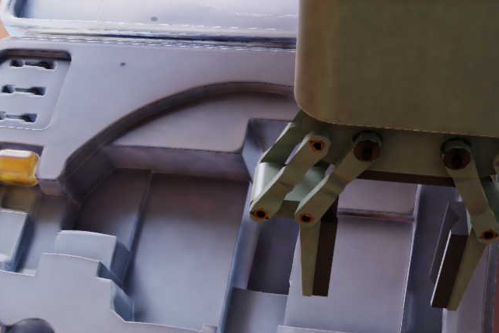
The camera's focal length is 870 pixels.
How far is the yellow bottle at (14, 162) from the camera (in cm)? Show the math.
Physical size ≈ 2.4 cm
Edges: (12, 184), (16, 149)
Size in the image = √((16 − 12)² + (184 − 149)²) = 35 px
Distance = focal length × physical size ÷ size in the image = 870 × 2.4 ÷ 35 = 59.7 cm
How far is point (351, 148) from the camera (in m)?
0.34
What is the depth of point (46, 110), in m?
0.60
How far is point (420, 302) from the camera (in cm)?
53.2
